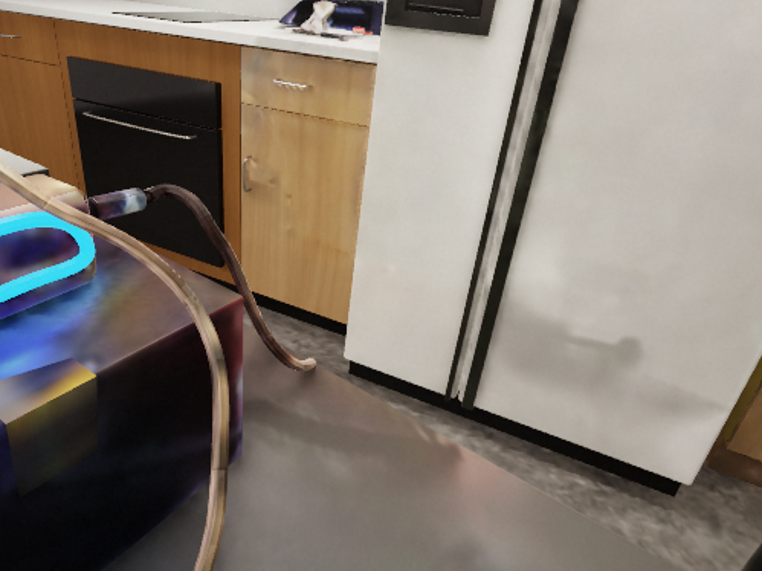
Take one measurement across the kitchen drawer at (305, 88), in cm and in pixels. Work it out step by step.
Physical size ≈ 14.8 cm
Opposite edges: (302, 114), (310, 55)
Apparent size = sqrt((310 - 302)^2 + (114 - 55)^2) = 60 px
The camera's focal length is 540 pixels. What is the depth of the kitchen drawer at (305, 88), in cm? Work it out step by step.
Distance = focal length * physical size / apparent size = 540 * 14.8 / 60 = 133.2 cm
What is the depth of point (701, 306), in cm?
103.1
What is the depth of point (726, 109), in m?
0.899
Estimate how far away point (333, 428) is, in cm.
29.0
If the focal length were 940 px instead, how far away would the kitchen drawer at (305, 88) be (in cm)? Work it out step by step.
Distance = focal length * physical size / apparent size = 940 * 14.8 / 60 = 231.9 cm
